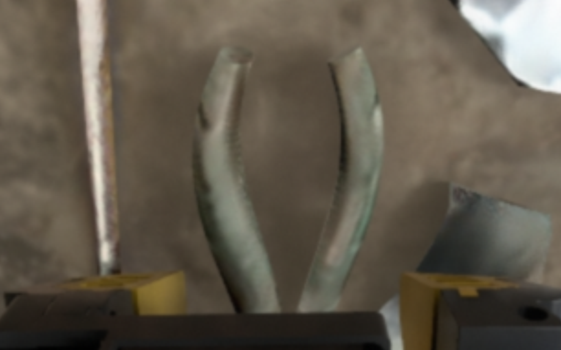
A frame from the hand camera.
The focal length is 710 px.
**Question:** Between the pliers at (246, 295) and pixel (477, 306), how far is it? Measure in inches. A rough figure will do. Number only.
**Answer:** 4

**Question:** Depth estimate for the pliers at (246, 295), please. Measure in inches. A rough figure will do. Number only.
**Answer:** 9

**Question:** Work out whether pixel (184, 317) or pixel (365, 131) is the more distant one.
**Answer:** pixel (365, 131)

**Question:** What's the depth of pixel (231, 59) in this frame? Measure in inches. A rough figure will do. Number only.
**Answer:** 7

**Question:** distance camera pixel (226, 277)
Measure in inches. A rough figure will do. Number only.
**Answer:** 8

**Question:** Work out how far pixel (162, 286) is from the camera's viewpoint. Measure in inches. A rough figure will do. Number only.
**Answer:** 7

